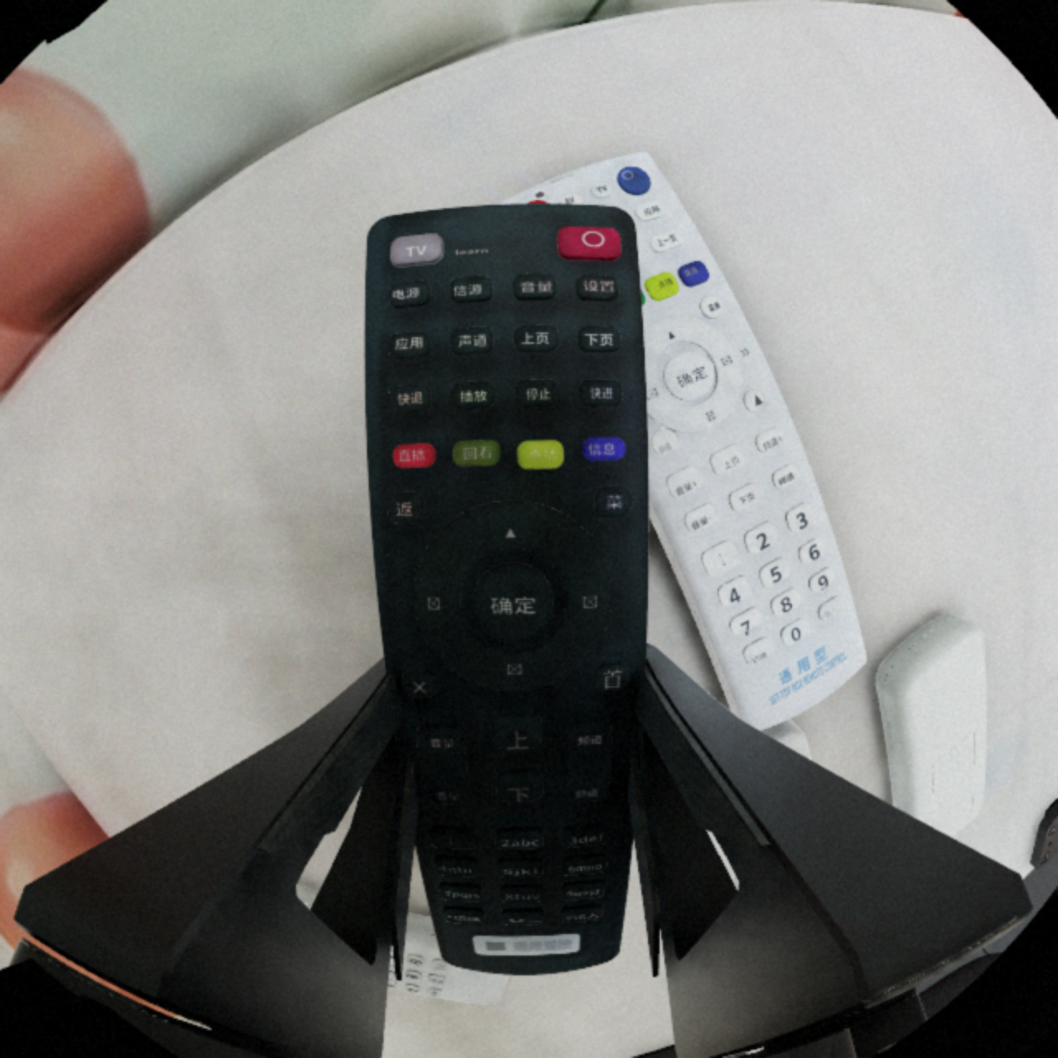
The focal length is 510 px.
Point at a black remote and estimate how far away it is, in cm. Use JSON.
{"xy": [549, 513], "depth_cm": 7.9}
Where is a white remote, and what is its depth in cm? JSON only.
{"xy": [946, 794], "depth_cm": 15.2}
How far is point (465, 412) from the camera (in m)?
0.08
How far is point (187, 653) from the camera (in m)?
0.16
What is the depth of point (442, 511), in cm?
8.0
